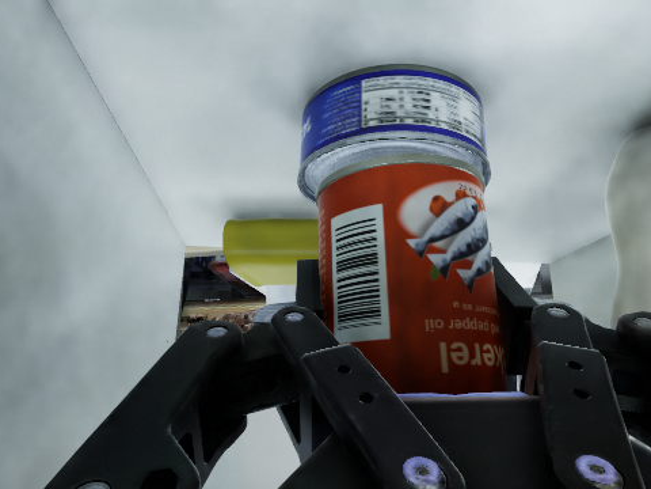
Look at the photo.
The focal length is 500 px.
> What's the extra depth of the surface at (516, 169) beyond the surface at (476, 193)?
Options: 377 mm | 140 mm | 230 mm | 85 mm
140 mm
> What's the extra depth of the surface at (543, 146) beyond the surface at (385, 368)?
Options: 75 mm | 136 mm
136 mm
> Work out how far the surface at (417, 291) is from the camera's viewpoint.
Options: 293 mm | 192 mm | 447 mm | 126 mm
126 mm
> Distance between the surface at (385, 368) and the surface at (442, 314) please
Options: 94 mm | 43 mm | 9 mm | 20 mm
20 mm
